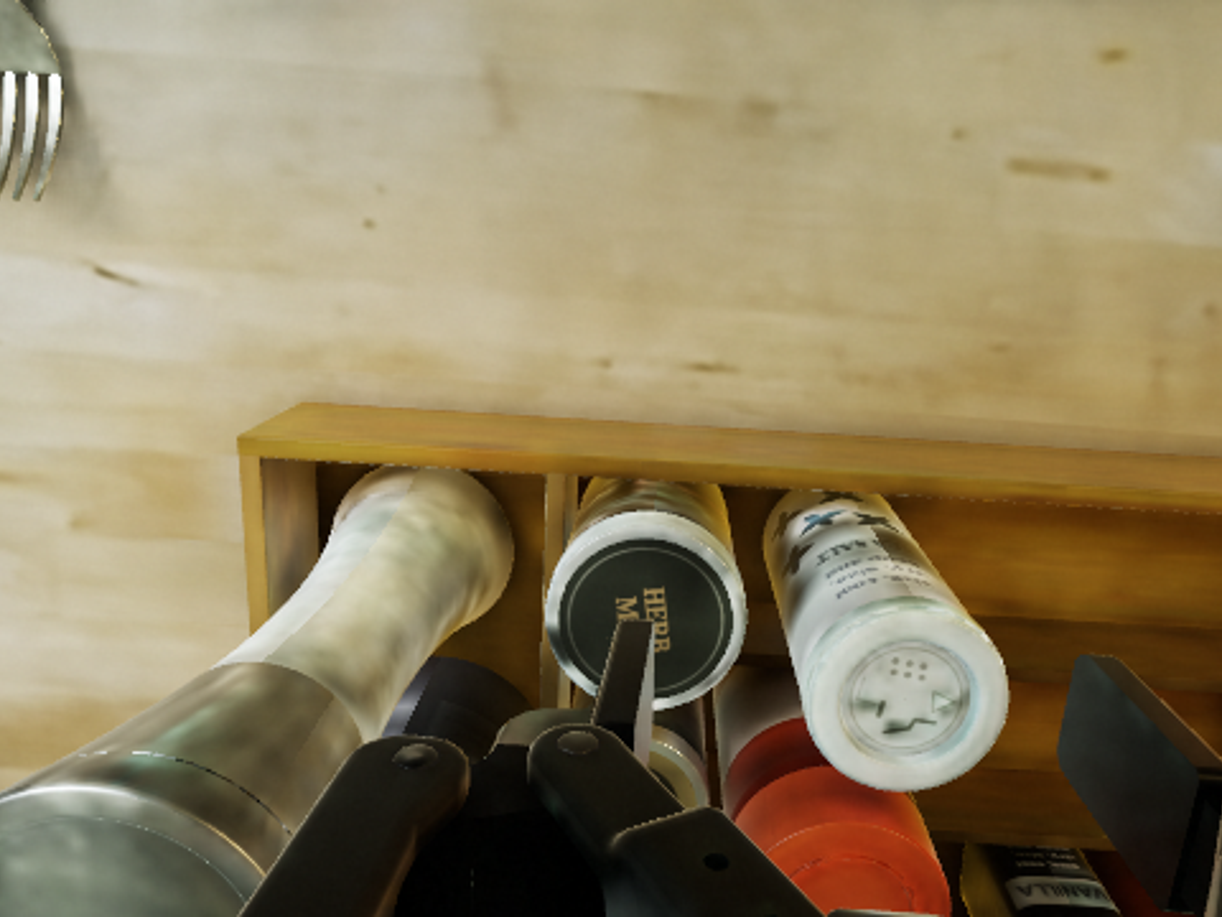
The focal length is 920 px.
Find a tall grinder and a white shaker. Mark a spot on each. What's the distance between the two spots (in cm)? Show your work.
Tall grinder: pixel (421, 587), depth ≈ 26.7 cm
White shaker: pixel (856, 564), depth ≈ 24.9 cm
Offset in the image plane ≈ 12.3 cm
Depth offset = 26.7 - 24.9 = 1.8 cm
Distance = sqrt(offset in the image plane^2 + depth offset^2) = sqrt(12.3^2 + 1.8^2) = 12.4 cm
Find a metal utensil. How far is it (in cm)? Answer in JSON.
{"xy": [11, 49], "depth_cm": 29.0}
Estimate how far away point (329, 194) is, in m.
0.306
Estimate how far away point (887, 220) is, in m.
0.308
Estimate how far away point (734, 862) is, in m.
0.087
